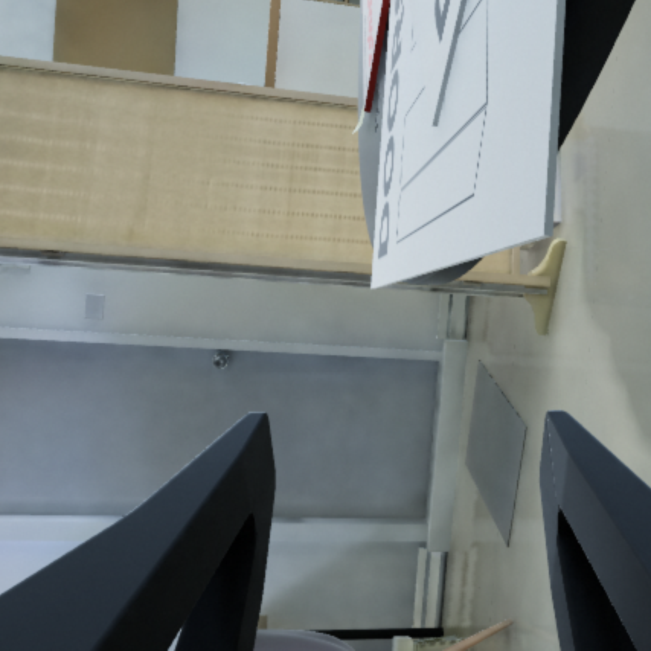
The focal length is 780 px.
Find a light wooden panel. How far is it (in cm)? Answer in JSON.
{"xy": [295, 198], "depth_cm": 205.1}
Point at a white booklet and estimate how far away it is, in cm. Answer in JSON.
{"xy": [470, 171], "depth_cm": 23.2}
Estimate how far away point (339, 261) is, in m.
2.045
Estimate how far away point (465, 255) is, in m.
0.230
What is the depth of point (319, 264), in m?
2.025
